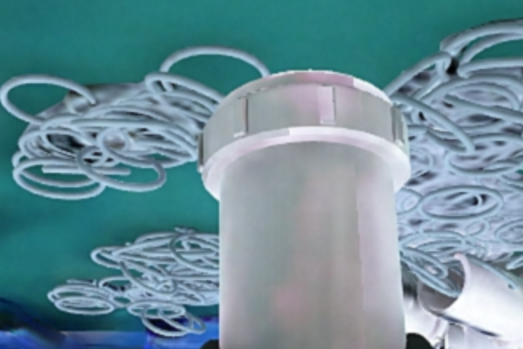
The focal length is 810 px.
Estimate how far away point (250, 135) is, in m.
0.10
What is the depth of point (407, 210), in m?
0.25
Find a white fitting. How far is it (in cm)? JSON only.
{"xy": [298, 320], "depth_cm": 9.6}
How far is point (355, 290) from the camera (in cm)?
9.8
